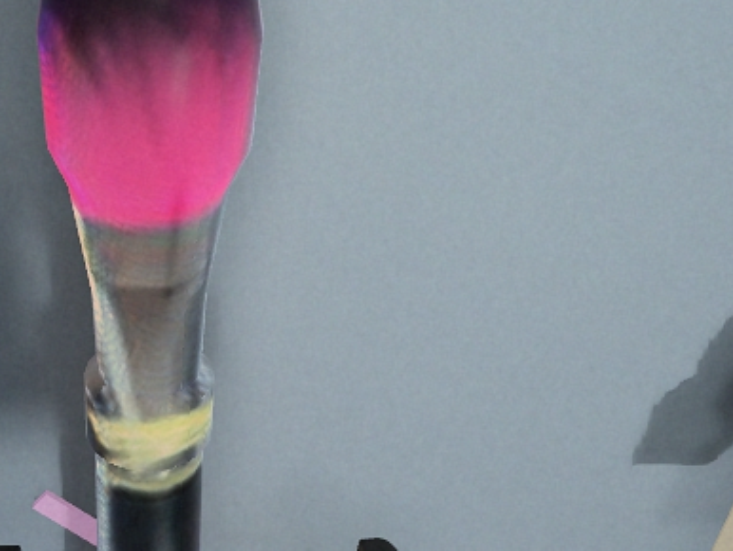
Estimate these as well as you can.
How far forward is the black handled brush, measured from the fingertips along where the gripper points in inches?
0.4 inches

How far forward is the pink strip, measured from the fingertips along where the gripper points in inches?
1.2 inches

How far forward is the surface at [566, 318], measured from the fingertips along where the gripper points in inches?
1.3 inches

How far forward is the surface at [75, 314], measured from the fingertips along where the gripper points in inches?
1.3 inches

